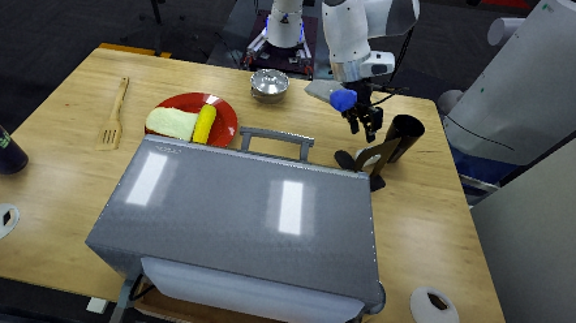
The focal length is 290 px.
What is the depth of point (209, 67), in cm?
101.9
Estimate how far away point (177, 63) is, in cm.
102.3
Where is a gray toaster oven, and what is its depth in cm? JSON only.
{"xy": [293, 255], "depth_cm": 37.7}
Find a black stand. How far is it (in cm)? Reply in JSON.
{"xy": [355, 166], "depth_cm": 65.9}
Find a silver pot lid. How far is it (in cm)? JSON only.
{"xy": [280, 84], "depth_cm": 89.3}
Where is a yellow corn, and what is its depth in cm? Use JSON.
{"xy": [203, 124], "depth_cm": 78.8}
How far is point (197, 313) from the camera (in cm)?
48.7
